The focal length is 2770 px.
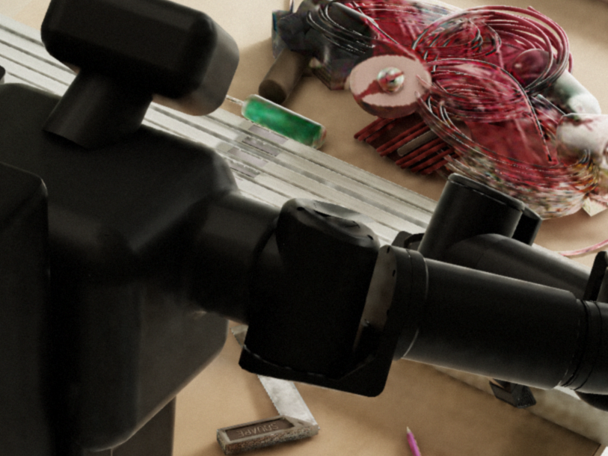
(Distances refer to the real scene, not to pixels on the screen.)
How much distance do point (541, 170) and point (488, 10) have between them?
46.6 cm

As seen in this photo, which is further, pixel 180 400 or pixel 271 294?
pixel 180 400

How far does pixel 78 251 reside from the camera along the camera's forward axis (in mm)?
2167

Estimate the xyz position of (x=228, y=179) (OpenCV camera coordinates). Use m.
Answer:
(-0.062, -0.040, 2.285)

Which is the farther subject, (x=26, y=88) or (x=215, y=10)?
(x=215, y=10)

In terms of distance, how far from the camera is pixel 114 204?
2.200 m

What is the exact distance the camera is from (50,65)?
3.315 meters

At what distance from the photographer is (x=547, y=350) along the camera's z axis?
2262mm

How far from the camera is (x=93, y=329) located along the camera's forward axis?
86.15 inches

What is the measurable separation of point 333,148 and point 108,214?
110.3cm

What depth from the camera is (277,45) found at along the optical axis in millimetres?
3401

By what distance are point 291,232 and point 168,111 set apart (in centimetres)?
105.2

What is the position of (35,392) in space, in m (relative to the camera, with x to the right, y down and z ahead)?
(-0.213, 0.130, 2.198)

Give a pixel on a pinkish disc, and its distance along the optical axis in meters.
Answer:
(382,80), 3.230 meters

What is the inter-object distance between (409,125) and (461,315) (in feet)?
3.315

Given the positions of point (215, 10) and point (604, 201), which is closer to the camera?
point (604, 201)

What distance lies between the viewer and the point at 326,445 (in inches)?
112.10

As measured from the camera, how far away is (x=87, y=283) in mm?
2167
